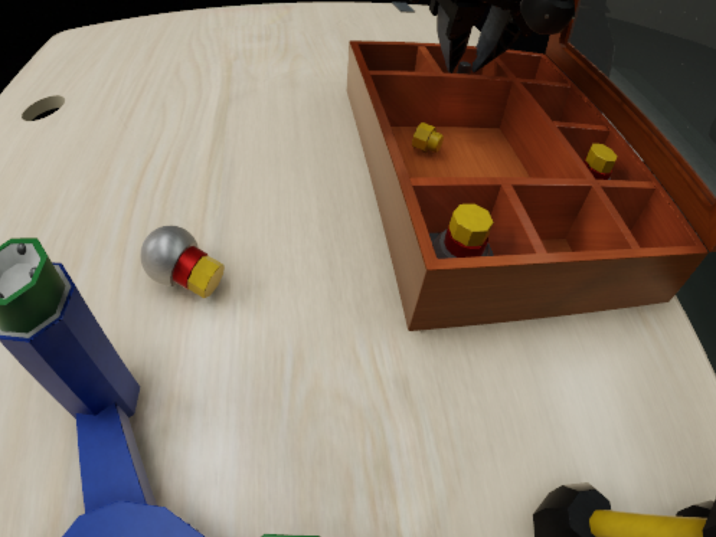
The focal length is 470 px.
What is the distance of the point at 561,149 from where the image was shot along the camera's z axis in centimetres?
29.4

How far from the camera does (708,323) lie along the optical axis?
0.459 meters

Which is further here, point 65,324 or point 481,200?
point 481,200

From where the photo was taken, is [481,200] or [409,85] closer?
[481,200]

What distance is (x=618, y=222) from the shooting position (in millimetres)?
244

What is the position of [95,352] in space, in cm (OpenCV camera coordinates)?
(-10.3, 3.3, 16.2)

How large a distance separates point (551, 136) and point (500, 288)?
14.6 cm

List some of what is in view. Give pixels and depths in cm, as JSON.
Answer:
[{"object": "yellow octagonal block", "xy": [202, 281], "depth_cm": 23.5}, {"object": "silver ball", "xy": [166, 249], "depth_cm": 22.8}]

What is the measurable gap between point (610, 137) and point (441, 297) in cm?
21.3

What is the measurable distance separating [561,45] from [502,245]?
245 mm

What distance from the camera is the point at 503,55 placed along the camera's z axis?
390 millimetres

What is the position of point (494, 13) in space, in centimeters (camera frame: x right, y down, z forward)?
(11.2, -20.0, 32.1)

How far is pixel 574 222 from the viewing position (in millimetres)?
288

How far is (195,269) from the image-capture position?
0.769 feet

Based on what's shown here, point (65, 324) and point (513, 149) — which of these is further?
point (513, 149)

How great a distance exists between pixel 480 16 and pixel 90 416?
342mm

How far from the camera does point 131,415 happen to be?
19.9 cm

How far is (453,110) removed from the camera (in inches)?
14.32
